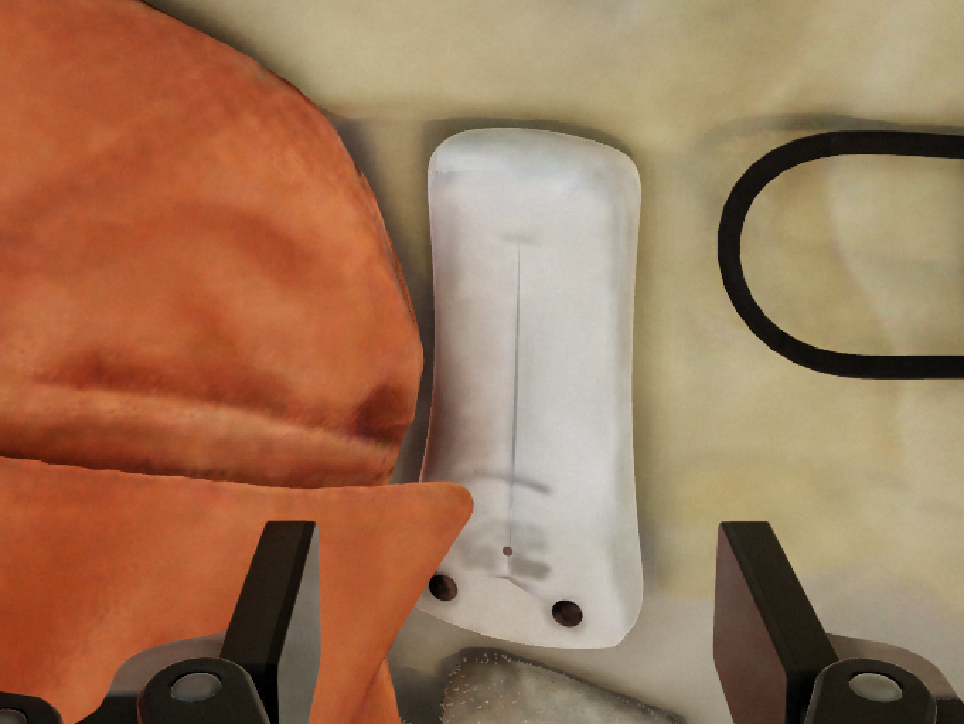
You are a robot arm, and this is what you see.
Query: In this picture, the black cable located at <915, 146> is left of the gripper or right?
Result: right
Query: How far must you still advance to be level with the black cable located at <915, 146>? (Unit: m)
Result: 0.098
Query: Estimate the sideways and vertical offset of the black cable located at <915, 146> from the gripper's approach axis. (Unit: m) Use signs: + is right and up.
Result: [0.087, 0.045]
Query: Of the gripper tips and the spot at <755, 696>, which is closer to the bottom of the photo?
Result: The spot at <755, 696>.
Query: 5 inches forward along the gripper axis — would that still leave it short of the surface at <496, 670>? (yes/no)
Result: Yes.
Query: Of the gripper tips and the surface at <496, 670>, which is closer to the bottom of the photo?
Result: The surface at <496, 670>.
